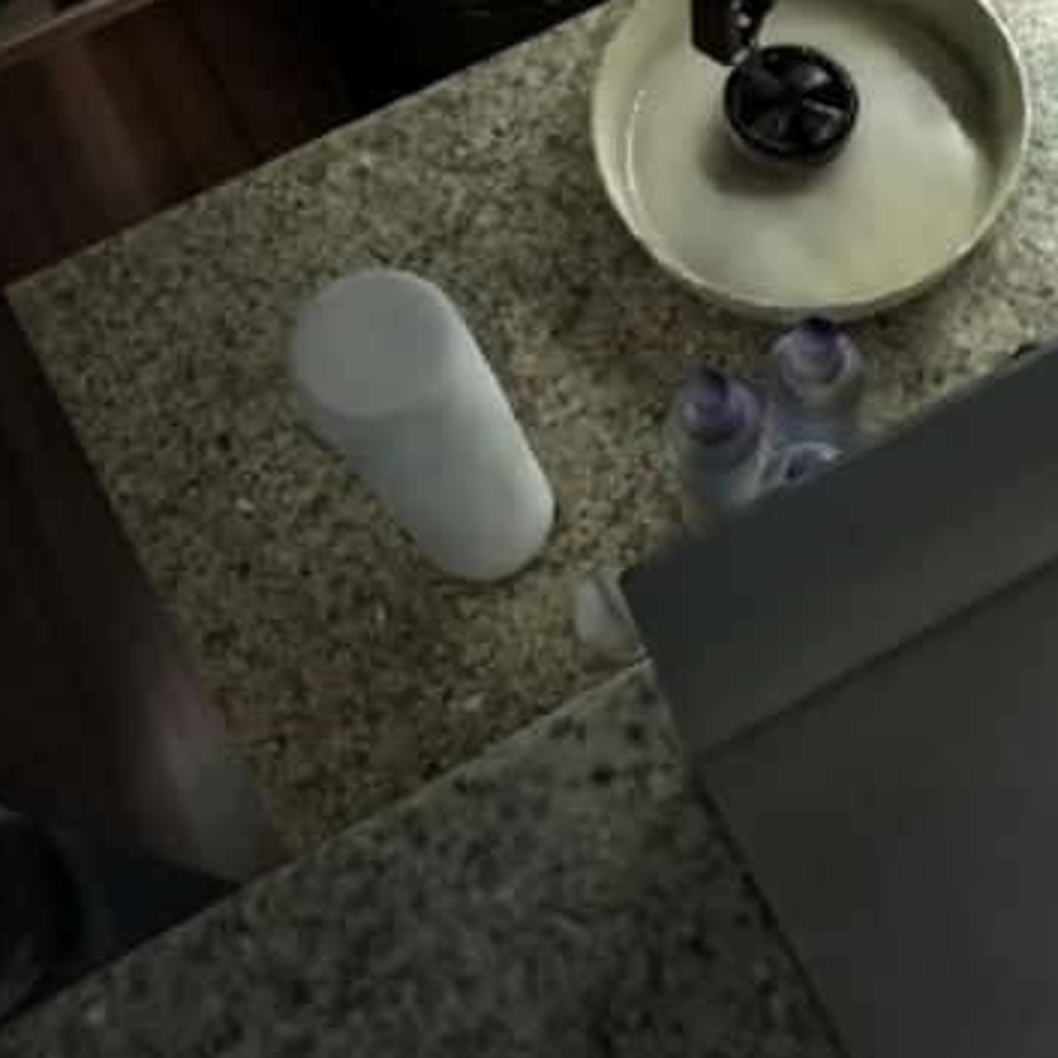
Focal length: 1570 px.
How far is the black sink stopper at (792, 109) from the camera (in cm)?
105.8
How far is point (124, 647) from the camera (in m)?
1.891
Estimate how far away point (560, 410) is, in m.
1.026
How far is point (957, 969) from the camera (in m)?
0.765
